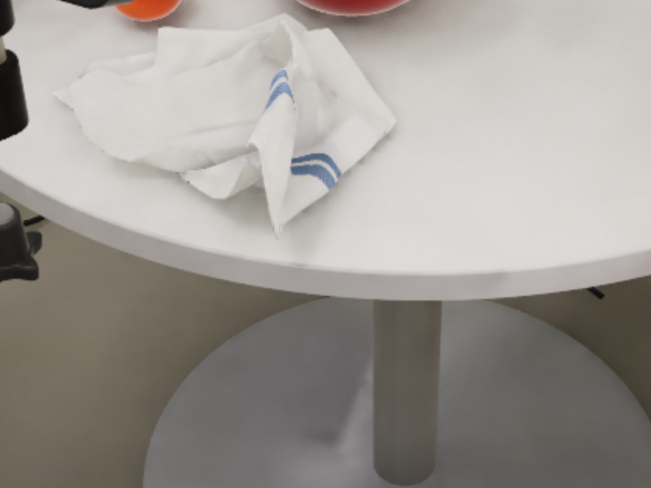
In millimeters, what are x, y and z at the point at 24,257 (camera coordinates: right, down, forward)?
(-168, 8, 912)

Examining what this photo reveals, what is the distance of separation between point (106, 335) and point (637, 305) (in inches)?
26.75

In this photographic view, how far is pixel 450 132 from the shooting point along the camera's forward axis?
1.150 metres

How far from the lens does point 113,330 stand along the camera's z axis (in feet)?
6.808

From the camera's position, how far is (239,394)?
6.427ft

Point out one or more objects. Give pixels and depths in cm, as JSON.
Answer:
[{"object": "white towel", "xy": [183, 116], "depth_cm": 112.2}]

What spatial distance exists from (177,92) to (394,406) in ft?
2.276

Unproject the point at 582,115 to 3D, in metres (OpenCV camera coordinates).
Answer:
(0.182, -0.092, 1.162)

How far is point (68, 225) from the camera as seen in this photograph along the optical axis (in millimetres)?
1115

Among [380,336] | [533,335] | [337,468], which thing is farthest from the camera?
[533,335]

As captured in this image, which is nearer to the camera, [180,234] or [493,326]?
[180,234]

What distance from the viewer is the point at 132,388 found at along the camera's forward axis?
2.001m

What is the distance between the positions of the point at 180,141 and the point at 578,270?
0.919ft

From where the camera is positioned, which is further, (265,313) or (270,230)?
(265,313)

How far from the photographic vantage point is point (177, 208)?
109.5cm

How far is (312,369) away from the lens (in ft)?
6.508

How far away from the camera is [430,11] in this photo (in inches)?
49.67

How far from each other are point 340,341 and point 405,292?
97.0cm
